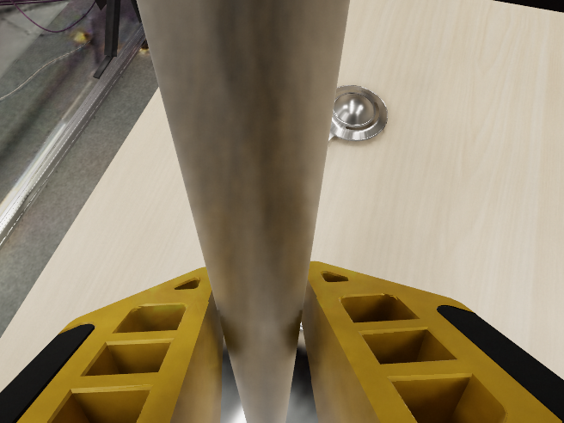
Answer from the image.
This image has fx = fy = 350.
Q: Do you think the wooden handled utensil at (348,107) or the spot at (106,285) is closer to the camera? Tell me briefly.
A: That would be the spot at (106,285).
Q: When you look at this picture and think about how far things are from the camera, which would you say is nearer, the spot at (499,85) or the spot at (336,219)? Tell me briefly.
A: That would be the spot at (336,219).
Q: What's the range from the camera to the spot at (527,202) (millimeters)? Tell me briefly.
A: Depth: 351 millimetres.
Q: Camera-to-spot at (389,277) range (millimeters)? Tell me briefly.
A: 319 millimetres from the camera.
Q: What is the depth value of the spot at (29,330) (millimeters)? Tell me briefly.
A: The depth is 290 millimetres.
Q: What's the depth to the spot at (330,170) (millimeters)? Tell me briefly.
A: About 360 millimetres from the camera.
